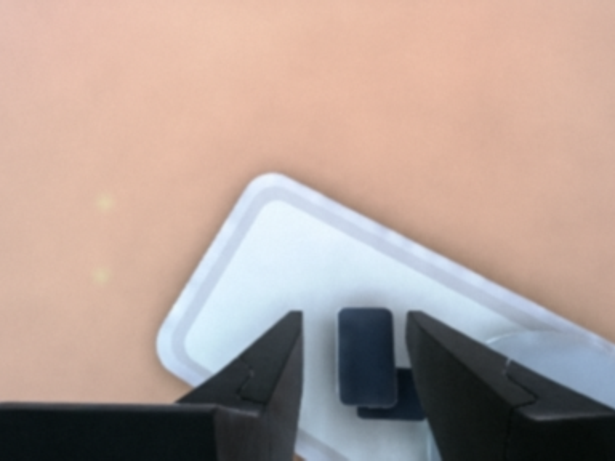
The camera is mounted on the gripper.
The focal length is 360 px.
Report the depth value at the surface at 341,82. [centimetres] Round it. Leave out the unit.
16

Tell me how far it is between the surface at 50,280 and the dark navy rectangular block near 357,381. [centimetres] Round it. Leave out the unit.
13

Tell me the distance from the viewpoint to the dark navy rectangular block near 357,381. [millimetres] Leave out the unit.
112

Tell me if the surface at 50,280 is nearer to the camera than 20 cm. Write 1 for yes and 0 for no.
1

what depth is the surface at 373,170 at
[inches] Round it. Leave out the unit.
6

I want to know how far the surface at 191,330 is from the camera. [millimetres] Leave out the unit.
130

